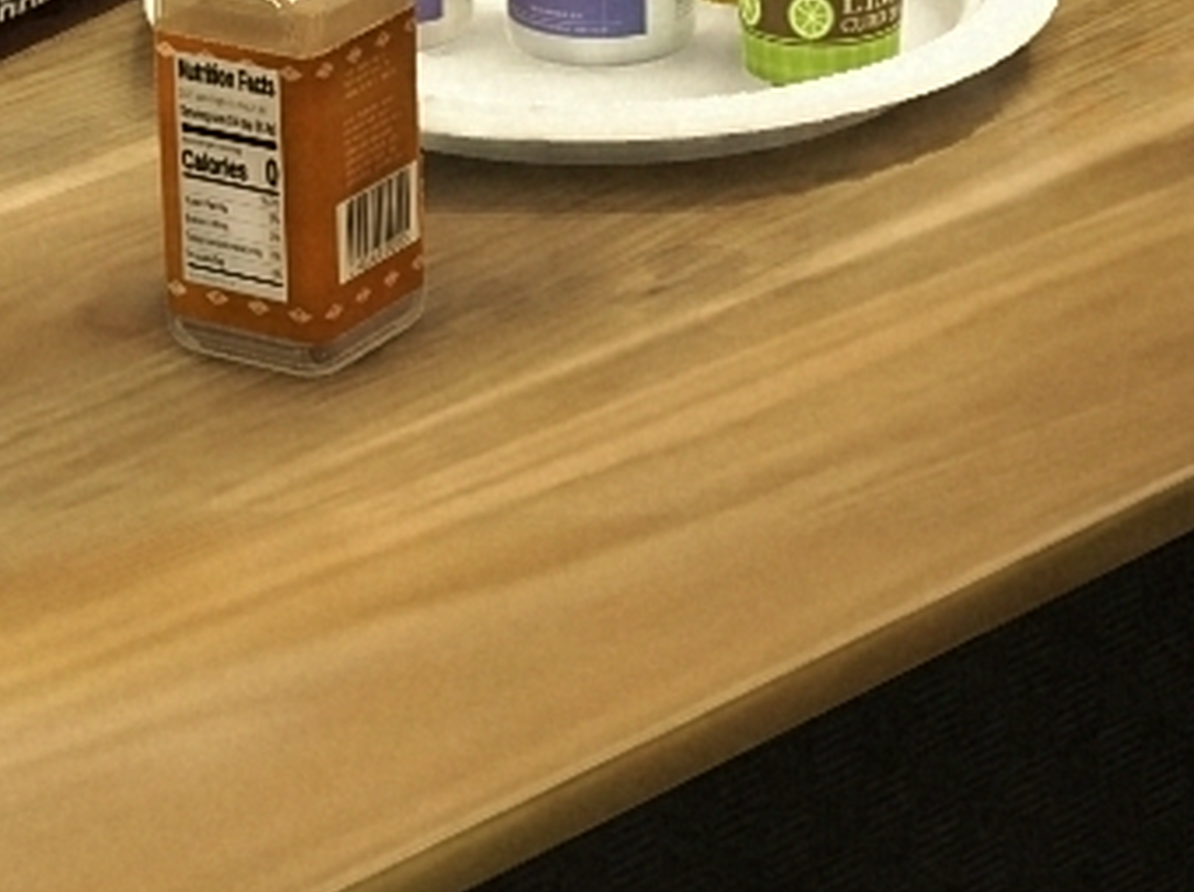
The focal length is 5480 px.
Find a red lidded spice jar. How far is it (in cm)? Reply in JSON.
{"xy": [250, 36], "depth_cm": 111.6}
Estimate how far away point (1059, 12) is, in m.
1.33
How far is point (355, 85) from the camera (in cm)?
112.5
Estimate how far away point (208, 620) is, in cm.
102.7
